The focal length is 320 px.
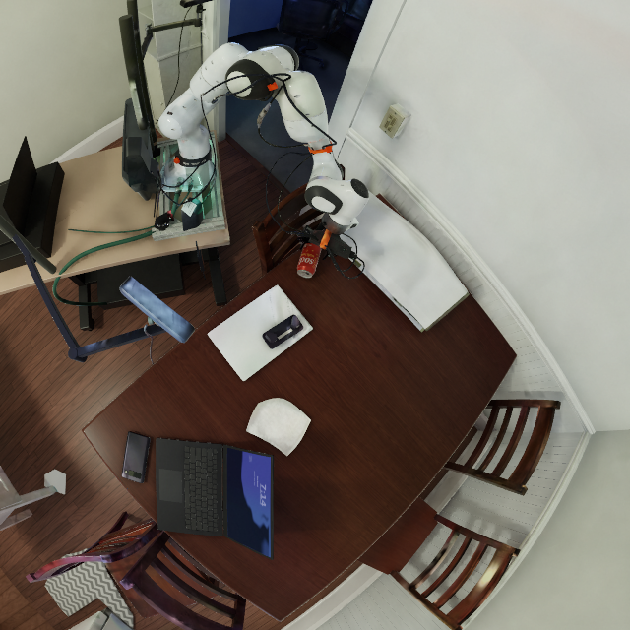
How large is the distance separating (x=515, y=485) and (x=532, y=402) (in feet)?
1.288

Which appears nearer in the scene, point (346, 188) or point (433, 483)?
point (346, 188)

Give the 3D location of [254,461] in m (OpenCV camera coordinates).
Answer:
(-0.171, 0.413, 0.822)

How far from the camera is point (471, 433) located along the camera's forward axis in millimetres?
1927

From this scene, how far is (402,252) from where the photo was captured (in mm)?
1097

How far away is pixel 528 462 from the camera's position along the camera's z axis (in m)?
0.988

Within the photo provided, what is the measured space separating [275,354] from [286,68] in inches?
33.24

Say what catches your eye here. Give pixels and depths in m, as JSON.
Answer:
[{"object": "chair", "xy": [543, 434], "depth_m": 1.014}, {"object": "laptop", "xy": [190, 471], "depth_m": 0.871}, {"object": "white napkin", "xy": [266, 419], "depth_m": 0.980}, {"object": "white rectangular mat", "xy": [242, 353], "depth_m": 1.017}]

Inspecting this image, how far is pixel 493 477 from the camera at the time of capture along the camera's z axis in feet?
3.434

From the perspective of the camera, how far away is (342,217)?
91.2 centimetres

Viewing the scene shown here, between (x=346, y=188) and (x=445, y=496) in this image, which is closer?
(x=346, y=188)

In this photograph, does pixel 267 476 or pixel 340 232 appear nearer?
pixel 267 476

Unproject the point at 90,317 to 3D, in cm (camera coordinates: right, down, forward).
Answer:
(-130.2, 1.4, 152.2)

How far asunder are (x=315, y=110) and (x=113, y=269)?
1.432m

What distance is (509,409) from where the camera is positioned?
1.248m

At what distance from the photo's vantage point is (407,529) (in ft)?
4.111

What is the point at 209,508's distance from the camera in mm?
848

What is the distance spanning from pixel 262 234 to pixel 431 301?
2.096 feet
